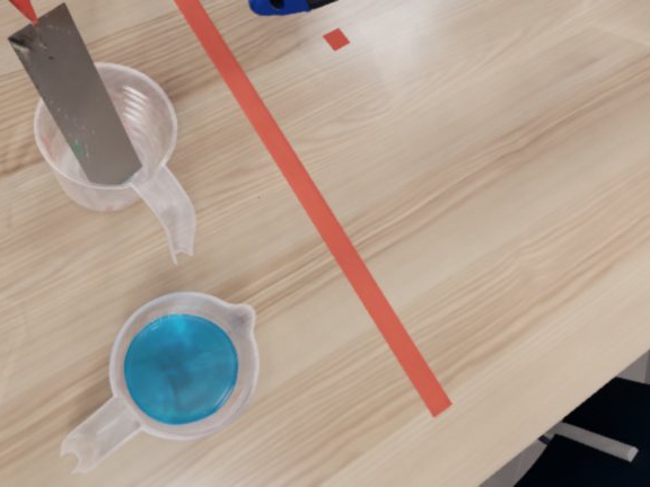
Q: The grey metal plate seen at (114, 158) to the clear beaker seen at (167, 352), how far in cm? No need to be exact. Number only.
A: 16
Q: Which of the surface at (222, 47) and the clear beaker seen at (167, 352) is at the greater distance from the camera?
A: surface at (222, 47)
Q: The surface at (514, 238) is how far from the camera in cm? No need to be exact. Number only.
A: 62
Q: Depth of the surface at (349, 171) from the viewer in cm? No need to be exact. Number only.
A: 60
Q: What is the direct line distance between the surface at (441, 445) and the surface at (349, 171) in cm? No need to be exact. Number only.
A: 24
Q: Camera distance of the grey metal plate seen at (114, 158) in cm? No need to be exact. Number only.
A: 52
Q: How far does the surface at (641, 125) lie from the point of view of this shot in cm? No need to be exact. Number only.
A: 69
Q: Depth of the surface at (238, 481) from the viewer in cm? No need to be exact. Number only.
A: 50
